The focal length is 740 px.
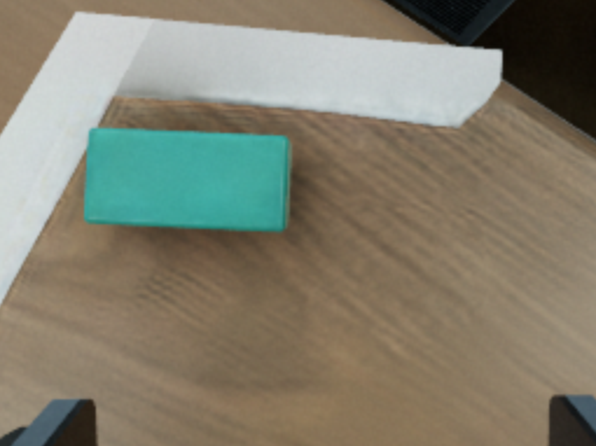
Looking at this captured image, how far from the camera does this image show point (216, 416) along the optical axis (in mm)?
253

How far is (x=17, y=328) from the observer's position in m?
0.25

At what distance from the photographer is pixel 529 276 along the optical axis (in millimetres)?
249

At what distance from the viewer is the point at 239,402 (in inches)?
9.95

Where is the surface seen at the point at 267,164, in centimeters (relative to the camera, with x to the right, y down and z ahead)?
(-0.9, -1.8, 22.0)

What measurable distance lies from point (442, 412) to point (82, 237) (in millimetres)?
134

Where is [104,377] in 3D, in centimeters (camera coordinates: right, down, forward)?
(-6.4, 5.1, 25.4)

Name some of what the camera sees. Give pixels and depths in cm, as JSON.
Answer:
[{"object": "green arch block", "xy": [192, 166], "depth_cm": 22.0}]

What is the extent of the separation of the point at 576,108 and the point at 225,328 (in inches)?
23.47

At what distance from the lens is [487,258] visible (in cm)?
24.9

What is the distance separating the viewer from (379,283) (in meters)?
0.25

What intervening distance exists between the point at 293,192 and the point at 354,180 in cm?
2.1

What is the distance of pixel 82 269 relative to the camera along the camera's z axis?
0.829ft

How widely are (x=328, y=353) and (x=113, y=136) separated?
0.10 meters

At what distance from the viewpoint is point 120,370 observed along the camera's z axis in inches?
9.98
